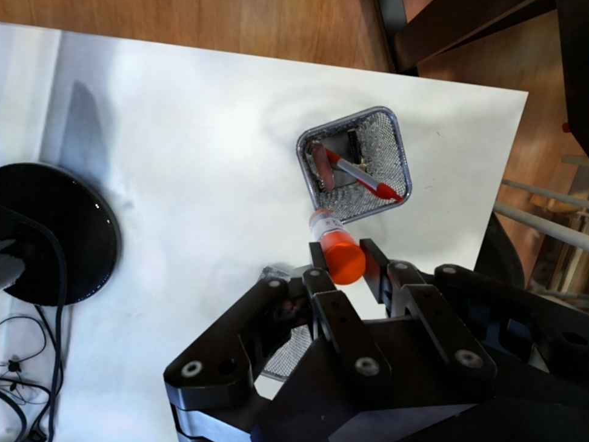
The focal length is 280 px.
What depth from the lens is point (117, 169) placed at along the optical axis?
0.368 meters

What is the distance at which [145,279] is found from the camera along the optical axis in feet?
1.355

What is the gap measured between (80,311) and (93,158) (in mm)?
236

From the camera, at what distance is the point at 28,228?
0.366 meters

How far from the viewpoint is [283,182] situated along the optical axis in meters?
0.379

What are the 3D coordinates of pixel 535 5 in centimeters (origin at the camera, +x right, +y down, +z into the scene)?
(72.9, -65.1, 83.1)

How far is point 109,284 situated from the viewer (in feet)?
1.356

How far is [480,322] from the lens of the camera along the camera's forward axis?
0.114 meters

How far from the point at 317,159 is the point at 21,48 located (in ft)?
1.211

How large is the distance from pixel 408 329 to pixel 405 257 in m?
0.350

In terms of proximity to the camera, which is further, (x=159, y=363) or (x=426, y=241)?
(x=159, y=363)

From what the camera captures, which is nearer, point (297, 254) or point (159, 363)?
point (297, 254)

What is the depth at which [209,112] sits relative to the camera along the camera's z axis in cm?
35.2

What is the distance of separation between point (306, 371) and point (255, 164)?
0.320 metres

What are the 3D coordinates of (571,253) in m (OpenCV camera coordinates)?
(1.240, 0.143, 1.232)

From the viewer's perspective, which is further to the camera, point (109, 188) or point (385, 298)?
point (109, 188)

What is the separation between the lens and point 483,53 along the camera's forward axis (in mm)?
1004
